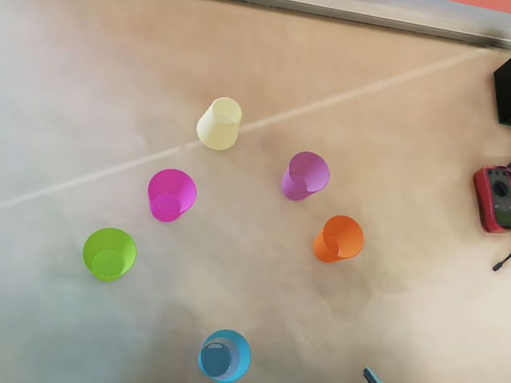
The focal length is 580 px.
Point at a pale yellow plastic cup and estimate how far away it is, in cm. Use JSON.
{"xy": [224, 130], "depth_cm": 102.9}
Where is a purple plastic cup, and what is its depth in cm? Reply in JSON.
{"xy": [304, 174], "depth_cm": 111.3}
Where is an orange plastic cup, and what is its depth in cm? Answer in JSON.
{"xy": [340, 234], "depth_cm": 108.2}
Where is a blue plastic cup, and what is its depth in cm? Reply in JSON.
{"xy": [221, 353], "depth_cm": 92.2}
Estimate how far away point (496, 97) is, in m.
1.35
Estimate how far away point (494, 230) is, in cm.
119.0
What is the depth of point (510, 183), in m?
1.23
